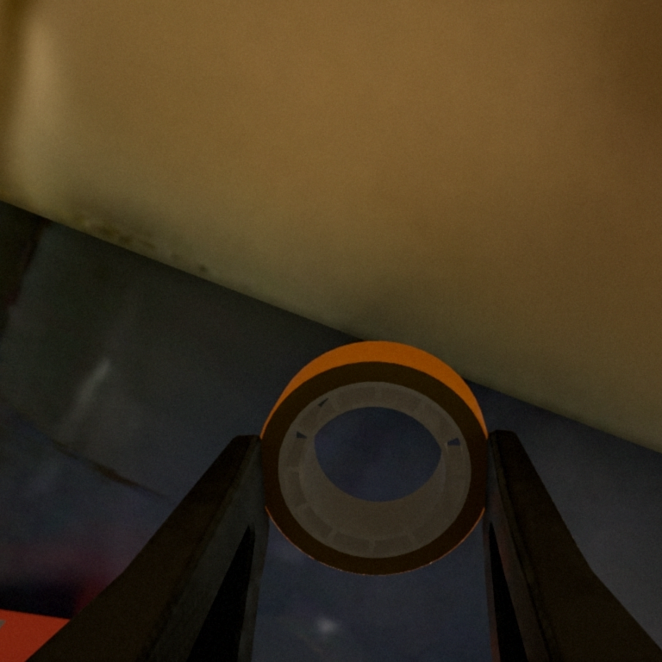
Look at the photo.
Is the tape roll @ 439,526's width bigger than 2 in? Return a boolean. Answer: false
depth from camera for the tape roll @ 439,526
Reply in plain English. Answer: The camera is separated from the tape roll @ 439,526 by 4 in.
